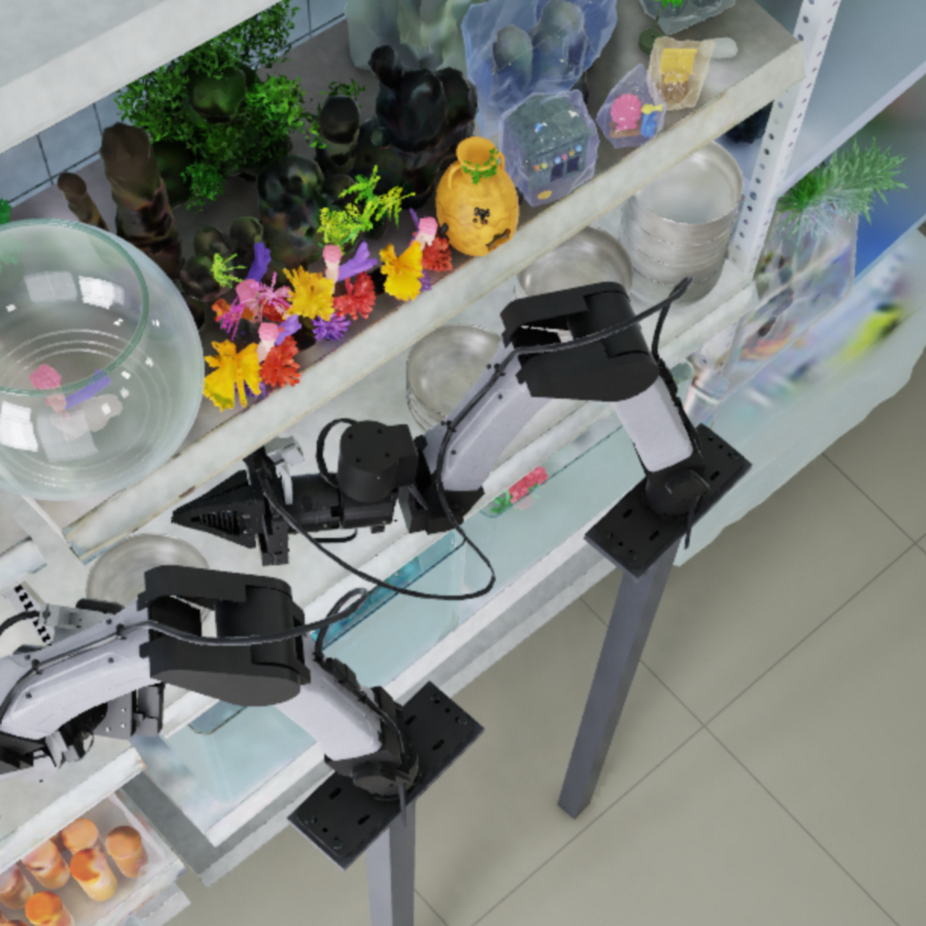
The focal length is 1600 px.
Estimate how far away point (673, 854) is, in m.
2.867
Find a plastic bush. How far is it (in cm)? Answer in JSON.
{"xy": [202, 137], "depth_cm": 138.6}
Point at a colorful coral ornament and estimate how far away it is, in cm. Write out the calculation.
Location: (406, 276)
Edges: (391, 295), (436, 230)
Apparent size = sqrt((436 - 391)^2 + (295 - 230)^2) = 79 px
Real size ≈ 7.2 cm
Depth = focal length * real size / apparent size = 1600 * 7.2 / 79 = 145.8 cm
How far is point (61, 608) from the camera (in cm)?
145.2
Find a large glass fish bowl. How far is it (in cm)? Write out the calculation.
Location: (44, 272)
Edges: (55, 218), (55, 499)
Apparent size = 499 - 218 = 281 px
Real size ≈ 23.3 cm
Depth = focal length * real size / apparent size = 1600 * 23.3 / 281 = 132.7 cm
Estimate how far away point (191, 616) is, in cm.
129.8
